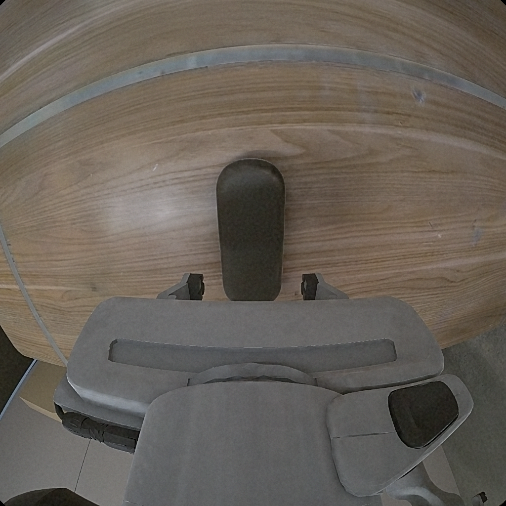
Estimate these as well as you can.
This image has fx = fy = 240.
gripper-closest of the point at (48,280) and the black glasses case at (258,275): black glasses case
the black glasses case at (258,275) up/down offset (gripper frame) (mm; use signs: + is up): -23
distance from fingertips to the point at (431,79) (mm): 304
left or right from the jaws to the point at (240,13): left
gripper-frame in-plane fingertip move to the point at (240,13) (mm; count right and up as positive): -12, 246
